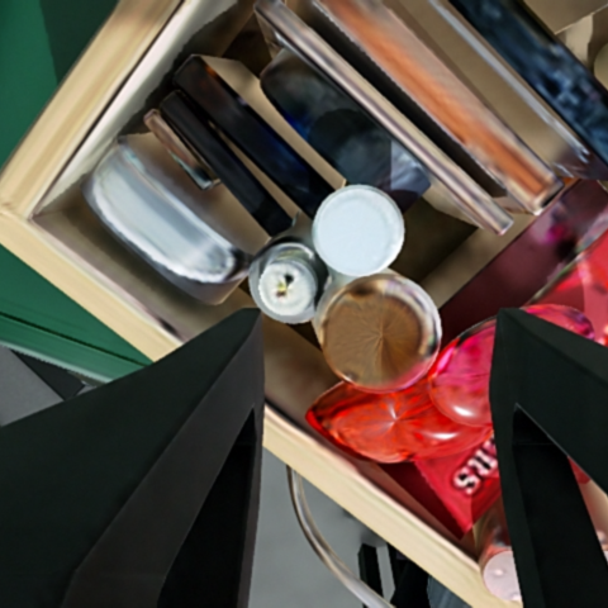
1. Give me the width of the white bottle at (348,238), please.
1.7 centimetres.
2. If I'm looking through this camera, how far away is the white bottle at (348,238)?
16.0 centimetres.
